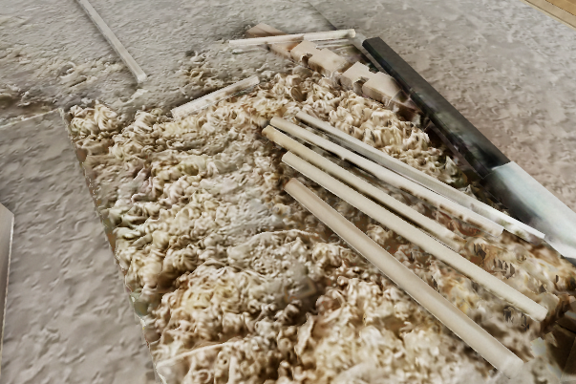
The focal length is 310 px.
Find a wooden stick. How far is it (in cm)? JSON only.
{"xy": [469, 215], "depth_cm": 21.8}
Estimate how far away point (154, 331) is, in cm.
19.0
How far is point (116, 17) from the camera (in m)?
0.41
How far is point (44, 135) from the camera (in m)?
0.29
